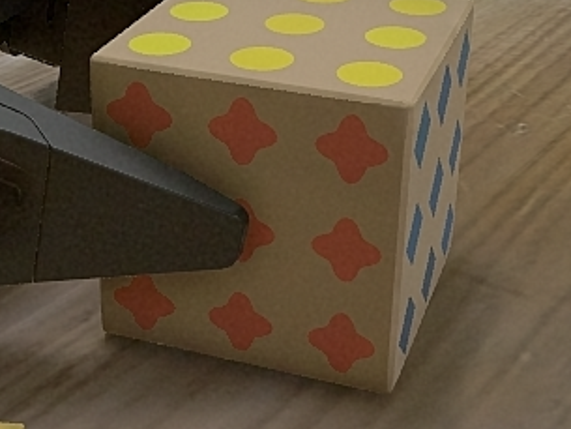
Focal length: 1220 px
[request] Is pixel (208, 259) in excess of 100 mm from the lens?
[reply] yep
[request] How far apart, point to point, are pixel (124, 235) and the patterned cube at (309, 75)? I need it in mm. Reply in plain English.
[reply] The actual distance between pixel (124, 235) and the patterned cube at (309, 75) is close to 42 mm.
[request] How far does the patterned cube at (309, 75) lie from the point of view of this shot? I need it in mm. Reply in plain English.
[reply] The range from the camera to the patterned cube at (309, 75) is 199 mm.
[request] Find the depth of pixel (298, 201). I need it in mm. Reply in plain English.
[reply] Seen from the camera, pixel (298, 201) lies at a depth of 205 mm.
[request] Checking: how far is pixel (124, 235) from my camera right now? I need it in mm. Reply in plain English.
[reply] Seen from the camera, pixel (124, 235) lies at a depth of 208 mm.
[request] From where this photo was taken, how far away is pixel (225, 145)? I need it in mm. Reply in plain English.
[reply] The depth of pixel (225, 145) is 204 mm.
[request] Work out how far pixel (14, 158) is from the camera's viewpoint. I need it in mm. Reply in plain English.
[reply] Pixel (14, 158) is at a depth of 201 mm.
